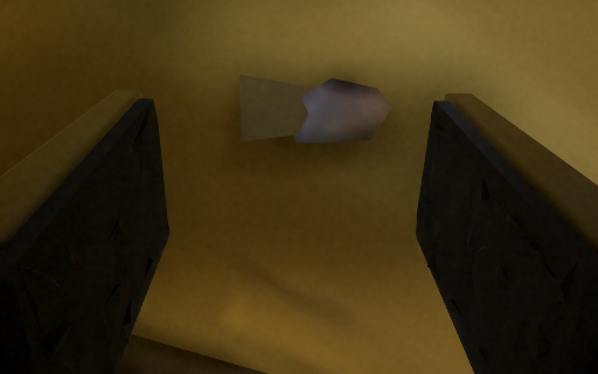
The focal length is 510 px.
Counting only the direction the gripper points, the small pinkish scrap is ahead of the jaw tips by 4.5 cm.
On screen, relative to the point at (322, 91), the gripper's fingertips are lower.
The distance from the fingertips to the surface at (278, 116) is 4.3 cm.
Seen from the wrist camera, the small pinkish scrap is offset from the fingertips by 0.7 cm left.
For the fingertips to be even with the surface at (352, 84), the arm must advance 5.0 cm.
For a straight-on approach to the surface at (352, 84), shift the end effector 1.5 cm right and 0.1 cm up.
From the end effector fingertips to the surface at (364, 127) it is 4.6 cm.
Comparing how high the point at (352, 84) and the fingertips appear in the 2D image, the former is higher.
